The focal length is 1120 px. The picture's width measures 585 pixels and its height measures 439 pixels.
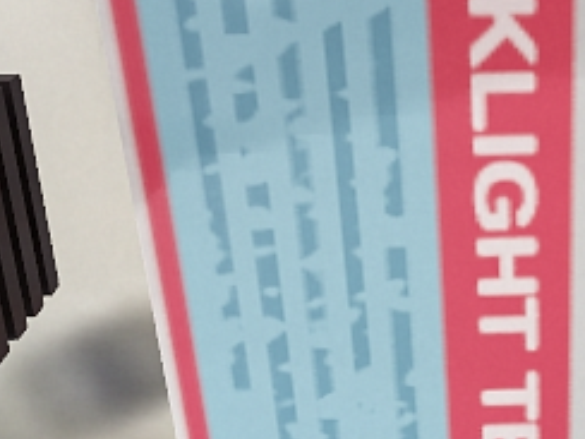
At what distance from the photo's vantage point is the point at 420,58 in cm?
8.7

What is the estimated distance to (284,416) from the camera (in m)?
0.104

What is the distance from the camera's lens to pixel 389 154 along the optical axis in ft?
0.299

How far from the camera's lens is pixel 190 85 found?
91 mm

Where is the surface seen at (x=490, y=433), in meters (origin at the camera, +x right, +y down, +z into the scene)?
(0.018, 0.020, 0.102)

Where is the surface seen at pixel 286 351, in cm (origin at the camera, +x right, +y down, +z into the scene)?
(0.0, 1.2, 10.1)

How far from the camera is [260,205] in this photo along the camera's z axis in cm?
9.5

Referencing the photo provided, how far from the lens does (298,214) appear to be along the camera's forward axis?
95mm

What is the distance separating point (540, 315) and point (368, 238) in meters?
0.017

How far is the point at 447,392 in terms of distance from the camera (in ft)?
0.330

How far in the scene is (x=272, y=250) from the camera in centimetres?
9.7
